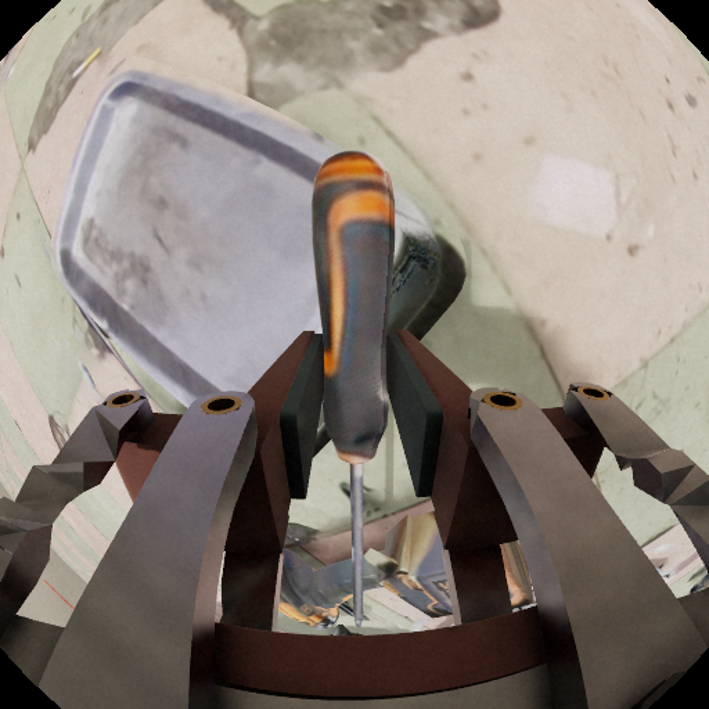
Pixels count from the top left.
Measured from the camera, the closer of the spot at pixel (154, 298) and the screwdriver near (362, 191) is the screwdriver near (362, 191).
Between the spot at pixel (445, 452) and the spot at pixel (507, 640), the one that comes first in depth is the spot at pixel (507, 640).
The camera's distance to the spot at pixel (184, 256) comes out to 19.7 cm.
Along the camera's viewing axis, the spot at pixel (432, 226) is 14.8 cm out.
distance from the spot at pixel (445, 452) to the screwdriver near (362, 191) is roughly 7.4 cm
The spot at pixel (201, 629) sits 1.3 cm from the camera.
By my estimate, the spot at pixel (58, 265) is 20.5 cm from the camera.
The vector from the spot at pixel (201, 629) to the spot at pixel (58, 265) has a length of 35.6 cm.
